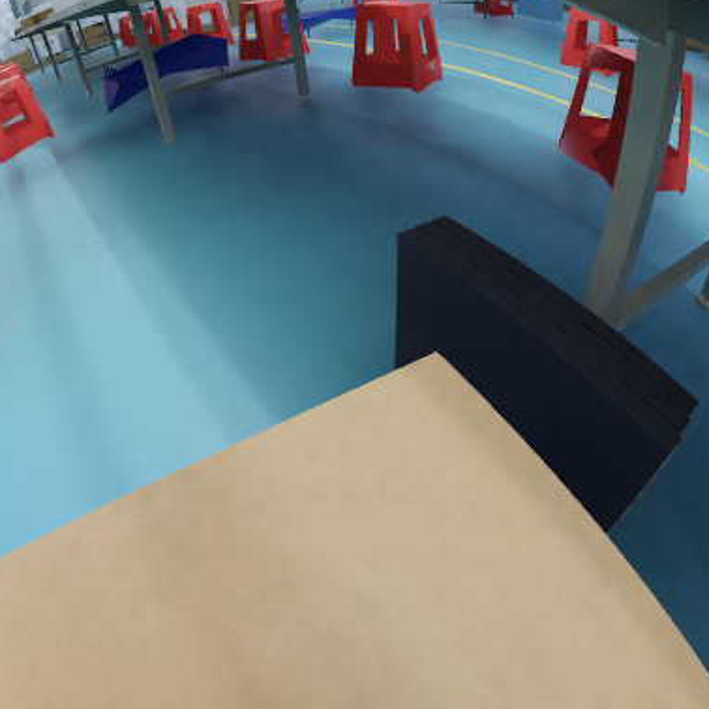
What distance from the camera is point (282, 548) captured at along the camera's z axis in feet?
0.93

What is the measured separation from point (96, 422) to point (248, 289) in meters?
0.47

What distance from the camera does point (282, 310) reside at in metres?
1.09

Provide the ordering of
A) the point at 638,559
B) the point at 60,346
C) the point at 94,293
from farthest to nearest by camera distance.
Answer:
the point at 94,293
the point at 60,346
the point at 638,559

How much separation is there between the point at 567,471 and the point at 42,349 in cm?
112.8

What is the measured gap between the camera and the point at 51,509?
741 mm

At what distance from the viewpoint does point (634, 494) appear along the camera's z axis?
474mm

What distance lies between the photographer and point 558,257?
4.053 ft

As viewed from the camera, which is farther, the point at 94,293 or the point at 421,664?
the point at 94,293

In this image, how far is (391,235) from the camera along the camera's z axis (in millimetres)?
1306

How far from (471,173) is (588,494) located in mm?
1299

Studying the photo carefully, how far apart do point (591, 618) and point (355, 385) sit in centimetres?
70.3

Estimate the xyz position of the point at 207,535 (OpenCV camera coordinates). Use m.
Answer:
(-0.090, 0.111, 0.287)

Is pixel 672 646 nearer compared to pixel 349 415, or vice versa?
pixel 672 646

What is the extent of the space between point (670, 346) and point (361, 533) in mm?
1026

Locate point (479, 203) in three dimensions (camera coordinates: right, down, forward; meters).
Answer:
(0.375, -0.450, 1.437)

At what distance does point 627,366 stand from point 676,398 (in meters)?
0.06

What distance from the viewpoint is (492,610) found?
0.836 ft

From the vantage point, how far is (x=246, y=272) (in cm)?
120.8

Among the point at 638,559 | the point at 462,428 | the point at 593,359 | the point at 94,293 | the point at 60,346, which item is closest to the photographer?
the point at 462,428

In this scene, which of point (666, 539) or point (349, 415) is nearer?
point (349, 415)

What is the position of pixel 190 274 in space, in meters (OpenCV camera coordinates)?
(-0.405, -0.209, 1.220)

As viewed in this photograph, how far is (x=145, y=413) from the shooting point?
89.5 cm
